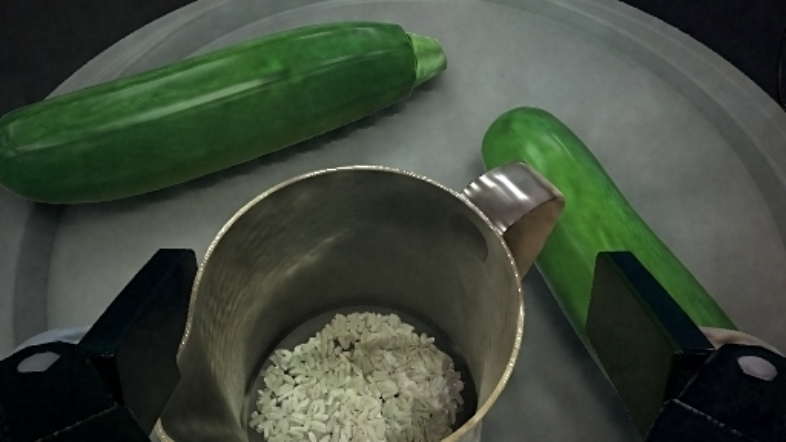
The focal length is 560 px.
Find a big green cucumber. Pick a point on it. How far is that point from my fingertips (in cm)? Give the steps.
Where the fingertips would meet: pixel (394, 261), depth ≈ 13.6 cm
Big green cucumber: pixel (226, 120), depth ≈ 21.3 cm
Forward = object depth - fingertip depth = 21.3 - 13.6 = 7.7 cm
Right of the fingertips ≈ -6.4 cm
Down from the fingertips ≈ -4.8 cm
Straight-line distance = √(forward² + right² + down²) = √(7.7² + (-6.4)² + (-4.8)²) = 11.1 cm
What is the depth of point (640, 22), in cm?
29.7
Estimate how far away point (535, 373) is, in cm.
19.5
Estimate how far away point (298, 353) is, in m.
0.185
